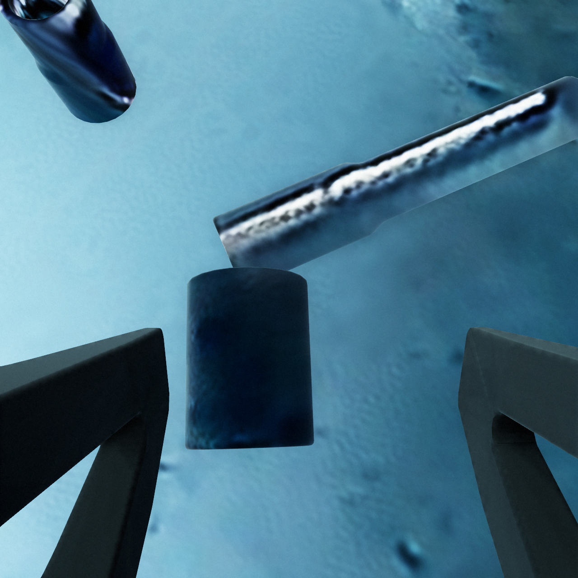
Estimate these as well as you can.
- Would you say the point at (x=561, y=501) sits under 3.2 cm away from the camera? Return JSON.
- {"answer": false}
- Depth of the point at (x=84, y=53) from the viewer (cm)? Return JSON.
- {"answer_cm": 11.8}
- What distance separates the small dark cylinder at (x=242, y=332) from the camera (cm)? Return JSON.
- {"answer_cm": 10.0}
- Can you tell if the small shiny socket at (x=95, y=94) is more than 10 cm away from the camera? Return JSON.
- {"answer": true}
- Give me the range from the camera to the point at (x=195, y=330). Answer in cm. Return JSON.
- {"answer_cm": 10.4}
